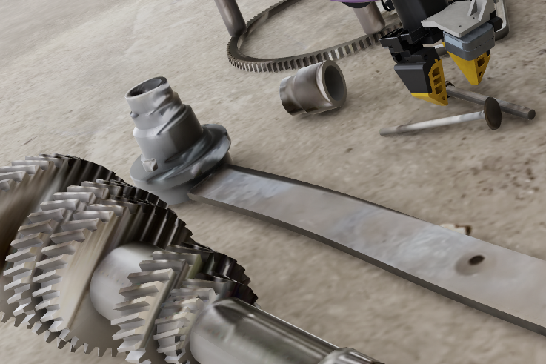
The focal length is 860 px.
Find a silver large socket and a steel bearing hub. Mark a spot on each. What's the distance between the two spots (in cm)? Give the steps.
Silver large socket: at (306, 96), depth ~ 108.1 cm
Steel bearing hub: at (177, 156), depth ~ 98.8 cm
Gap across the image ~ 15.8 cm
Depth gap = 108.1 - 98.8 = 9.3 cm
Distance = sqrt(gap across the image**2 + depth gap**2) = sqrt(15.8**2 + 9.3**2) = 18.3 cm
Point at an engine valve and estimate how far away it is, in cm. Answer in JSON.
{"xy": [490, 113], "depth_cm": 90.5}
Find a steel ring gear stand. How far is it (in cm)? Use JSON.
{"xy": [370, 27], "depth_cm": 125.6}
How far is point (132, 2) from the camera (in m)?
2.137
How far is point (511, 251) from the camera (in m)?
0.696
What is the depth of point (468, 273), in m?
0.689
